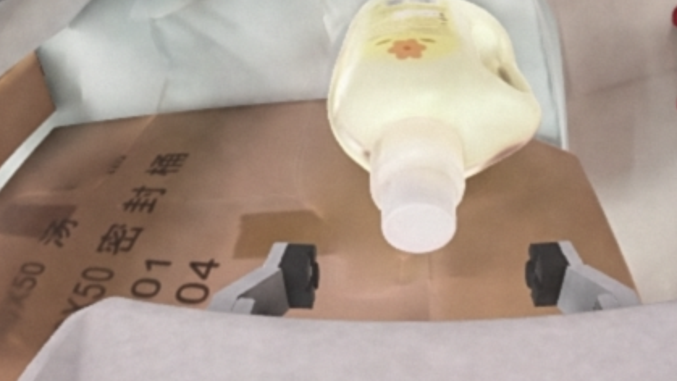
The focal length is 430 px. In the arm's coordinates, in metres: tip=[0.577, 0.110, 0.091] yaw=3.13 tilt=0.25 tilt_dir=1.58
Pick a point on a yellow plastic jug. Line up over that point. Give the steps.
Yellow plastic jug: pixel (448, 47)
Spot straight below the gripper: (412, 56)
Offset right in the image ≈ 0.025 m
Offset up in the image ≈ 0.001 m
Image right, in the arm's axes = (cos(yaw), sin(yaw)) = (cos(3.13), sin(3.13)) = (-1.000, 0.012)
Image up, in the arm's axes = (-sin(yaw), cos(yaw)) = (-0.012, -1.000)
Move = offset right · image right + offset up · image up = 0.025 · (-1.000, 0.012) + 0.001 · (-0.012, -1.000) = (-0.025, -0.001) m
Target = tip + move = (0.577, 0.110) + (-0.025, -0.001) = (0.552, 0.109) m
Length of the move = √((-0.025)² + (-0.001)²) = 0.025 m
Lined up before the move (within 0.02 m)? 0.025 ≥ 0.02, so no
